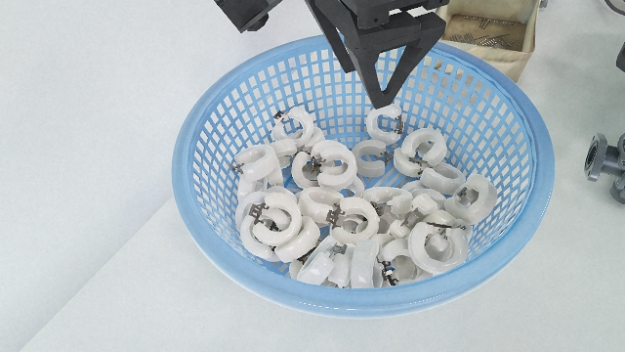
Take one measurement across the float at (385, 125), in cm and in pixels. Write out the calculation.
Actual span ≈ 3.6 cm
Edges: (367, 130), (401, 121)
Span in pixels = √((401 - 367)² + (130 - 121)²) = 35 px
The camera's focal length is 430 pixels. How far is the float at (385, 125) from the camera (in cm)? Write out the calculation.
Depth = focal length × actual span / span in pixels = 430 × 3.6 / 35 = 44.2 cm
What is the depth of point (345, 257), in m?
0.290
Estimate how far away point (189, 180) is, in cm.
30.6
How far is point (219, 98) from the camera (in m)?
0.370
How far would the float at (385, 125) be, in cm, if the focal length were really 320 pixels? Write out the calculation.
Depth = focal length × actual span / span in pixels = 320 × 3.6 / 35 = 32.9 cm
